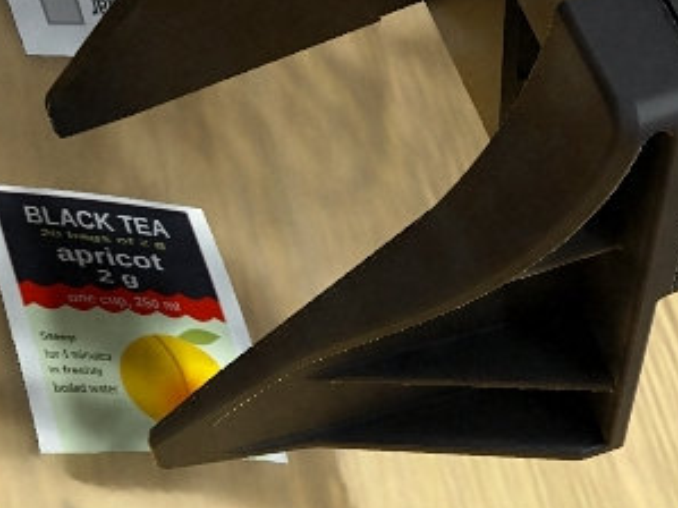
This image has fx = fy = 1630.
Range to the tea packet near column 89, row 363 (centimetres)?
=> Around 31.0 cm.
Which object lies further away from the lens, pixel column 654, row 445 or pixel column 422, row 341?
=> Pixel column 654, row 445.
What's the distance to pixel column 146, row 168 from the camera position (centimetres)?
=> Around 35.9 cm.
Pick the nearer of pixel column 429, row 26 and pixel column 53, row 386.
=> Pixel column 53, row 386.
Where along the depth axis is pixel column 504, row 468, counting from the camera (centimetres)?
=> Around 36.5 cm.
